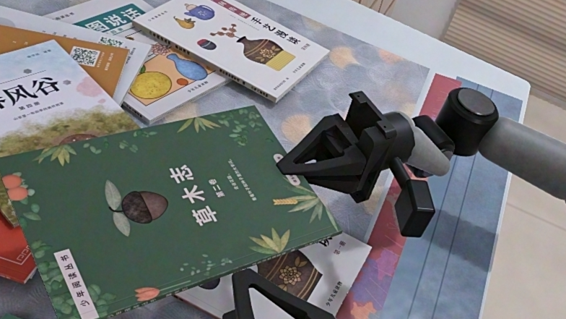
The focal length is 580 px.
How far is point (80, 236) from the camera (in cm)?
43.5
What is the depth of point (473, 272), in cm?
70.0
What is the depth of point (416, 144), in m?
0.599
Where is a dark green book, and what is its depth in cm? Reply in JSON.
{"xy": [107, 212], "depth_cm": 45.5}
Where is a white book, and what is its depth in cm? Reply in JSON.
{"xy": [200, 15], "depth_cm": 84.9}
